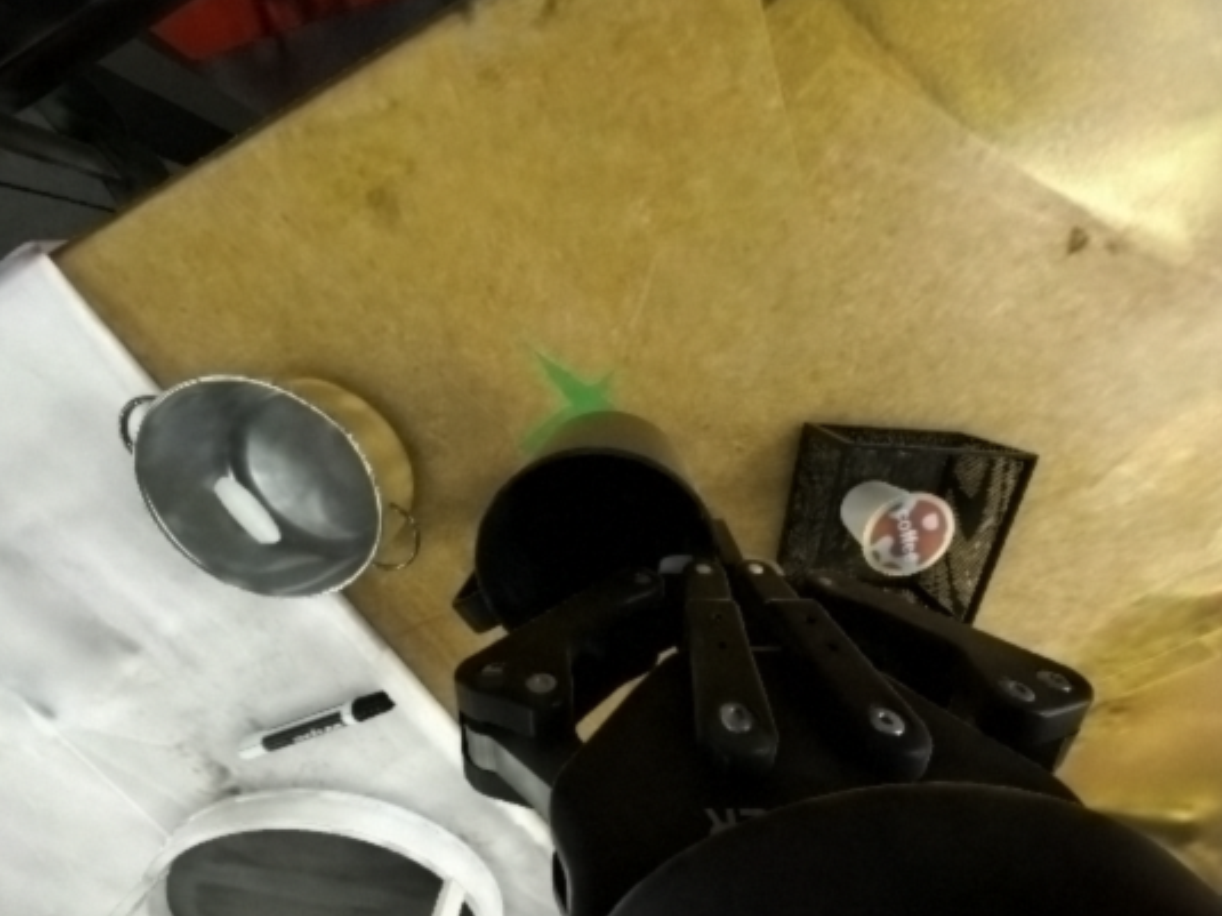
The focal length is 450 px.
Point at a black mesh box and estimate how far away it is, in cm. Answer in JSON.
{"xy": [971, 517], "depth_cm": 26.4}
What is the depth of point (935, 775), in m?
0.07
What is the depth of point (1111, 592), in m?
0.32
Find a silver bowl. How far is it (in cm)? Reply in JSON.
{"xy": [339, 471], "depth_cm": 27.7}
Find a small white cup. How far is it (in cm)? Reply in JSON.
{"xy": [914, 528], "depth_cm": 24.8}
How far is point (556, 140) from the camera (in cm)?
22.1
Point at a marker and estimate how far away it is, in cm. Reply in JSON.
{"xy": [247, 745], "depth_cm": 33.6}
